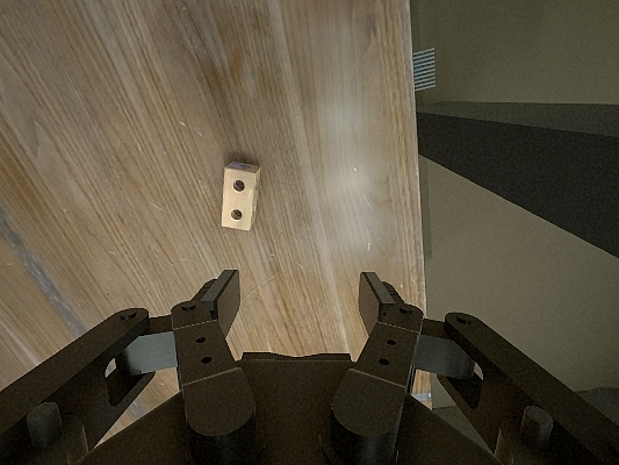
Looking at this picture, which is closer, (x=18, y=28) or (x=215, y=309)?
(x=215, y=309)

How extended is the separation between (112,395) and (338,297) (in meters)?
0.300

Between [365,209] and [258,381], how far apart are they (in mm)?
269

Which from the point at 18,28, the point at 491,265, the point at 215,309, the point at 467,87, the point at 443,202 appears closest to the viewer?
the point at 215,309

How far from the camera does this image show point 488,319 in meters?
1.486

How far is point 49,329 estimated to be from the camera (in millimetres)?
400

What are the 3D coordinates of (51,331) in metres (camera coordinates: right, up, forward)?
(-0.357, -0.138, 0.401)

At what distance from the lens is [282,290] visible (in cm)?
36.8

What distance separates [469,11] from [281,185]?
1.084 metres

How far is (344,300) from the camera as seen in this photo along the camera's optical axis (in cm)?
37.4

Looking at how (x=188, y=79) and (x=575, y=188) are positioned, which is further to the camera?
(x=575, y=188)

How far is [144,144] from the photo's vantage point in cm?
29.6

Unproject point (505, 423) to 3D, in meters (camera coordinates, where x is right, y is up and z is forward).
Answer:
(0.047, -0.045, 0.070)

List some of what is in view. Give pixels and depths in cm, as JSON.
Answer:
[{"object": "wooden block", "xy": [244, 209], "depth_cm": 29.2}]

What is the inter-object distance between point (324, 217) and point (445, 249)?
116.4 centimetres

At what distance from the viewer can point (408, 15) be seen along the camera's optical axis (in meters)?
0.249

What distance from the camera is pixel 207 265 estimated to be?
1.163ft

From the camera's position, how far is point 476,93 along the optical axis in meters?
1.058
